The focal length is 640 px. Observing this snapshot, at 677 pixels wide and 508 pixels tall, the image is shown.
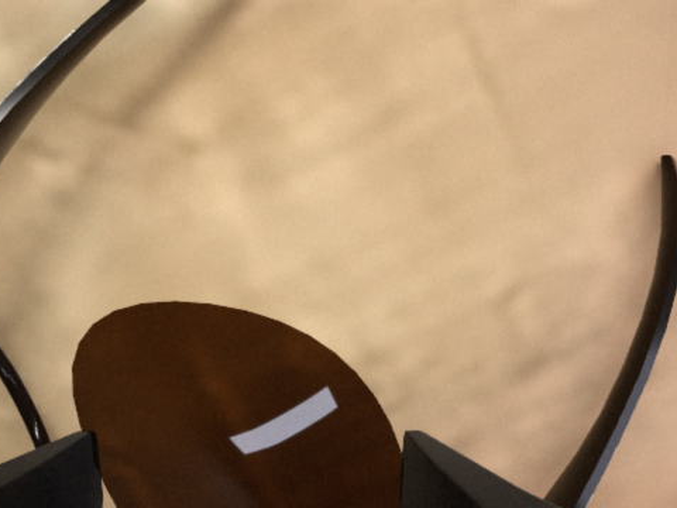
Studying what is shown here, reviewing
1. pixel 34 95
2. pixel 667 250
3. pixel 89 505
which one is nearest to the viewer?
pixel 89 505

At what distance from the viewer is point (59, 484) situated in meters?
0.08

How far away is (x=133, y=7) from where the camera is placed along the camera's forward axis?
127mm

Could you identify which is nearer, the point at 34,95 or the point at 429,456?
the point at 429,456

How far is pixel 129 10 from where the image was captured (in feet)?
0.42

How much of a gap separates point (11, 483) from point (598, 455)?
11.4cm

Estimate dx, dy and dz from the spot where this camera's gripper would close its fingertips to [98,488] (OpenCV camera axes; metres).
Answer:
(-0.024, 0.003, -0.003)

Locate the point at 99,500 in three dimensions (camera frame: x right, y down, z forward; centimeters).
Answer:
(-3.8, 3.9, 9.9)

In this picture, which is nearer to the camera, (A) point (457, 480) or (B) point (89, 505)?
(A) point (457, 480)

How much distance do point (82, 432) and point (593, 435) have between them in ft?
0.34

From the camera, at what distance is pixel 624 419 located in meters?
0.14

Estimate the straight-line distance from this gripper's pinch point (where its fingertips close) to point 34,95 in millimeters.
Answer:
82

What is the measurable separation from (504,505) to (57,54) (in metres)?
0.11

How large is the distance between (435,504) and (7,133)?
0.10 meters

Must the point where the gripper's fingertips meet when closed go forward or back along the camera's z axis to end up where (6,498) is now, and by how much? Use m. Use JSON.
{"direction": "back", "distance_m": 0.034}

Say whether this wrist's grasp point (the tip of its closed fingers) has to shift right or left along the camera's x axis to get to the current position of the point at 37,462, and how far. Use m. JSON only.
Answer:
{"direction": "left", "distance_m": 0.023}

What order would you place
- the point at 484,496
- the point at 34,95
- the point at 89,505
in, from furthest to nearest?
the point at 34,95 > the point at 89,505 > the point at 484,496

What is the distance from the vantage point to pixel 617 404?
0.457 feet

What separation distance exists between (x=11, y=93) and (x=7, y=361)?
7.3 cm

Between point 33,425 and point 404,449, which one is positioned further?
point 33,425

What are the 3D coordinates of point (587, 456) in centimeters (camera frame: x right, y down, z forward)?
(5.2, 4.3, 13.9)

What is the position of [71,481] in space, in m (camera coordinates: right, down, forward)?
(-0.037, 0.031, 0.086)

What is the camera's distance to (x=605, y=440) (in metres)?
0.14

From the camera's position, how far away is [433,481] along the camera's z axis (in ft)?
0.26

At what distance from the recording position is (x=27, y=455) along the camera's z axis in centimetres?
8.1

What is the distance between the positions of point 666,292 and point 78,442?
11.9 centimetres

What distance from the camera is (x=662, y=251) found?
0.480ft
